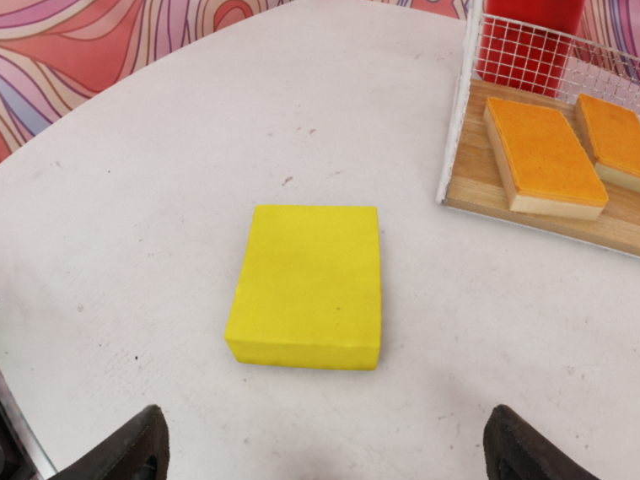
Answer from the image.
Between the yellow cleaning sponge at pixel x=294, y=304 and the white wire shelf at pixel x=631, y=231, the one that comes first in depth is the yellow cleaning sponge.
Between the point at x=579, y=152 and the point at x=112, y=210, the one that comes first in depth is the point at x=579, y=152.
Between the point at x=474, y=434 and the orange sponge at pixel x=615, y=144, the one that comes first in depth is the point at x=474, y=434.
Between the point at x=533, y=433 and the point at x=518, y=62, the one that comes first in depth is the point at x=533, y=433.
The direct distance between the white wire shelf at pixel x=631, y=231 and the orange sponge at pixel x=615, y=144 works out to 8.0cm.
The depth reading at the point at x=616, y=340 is 17.1cm.
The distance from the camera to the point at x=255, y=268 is 18.4cm.
